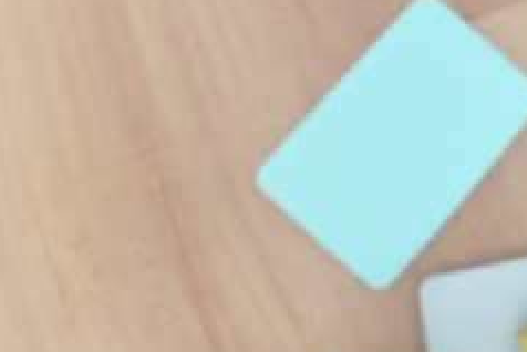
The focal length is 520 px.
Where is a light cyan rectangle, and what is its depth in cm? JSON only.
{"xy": [386, 200], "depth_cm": 20.8}
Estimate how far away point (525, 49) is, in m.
0.220
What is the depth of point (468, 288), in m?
0.201
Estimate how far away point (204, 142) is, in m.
0.213
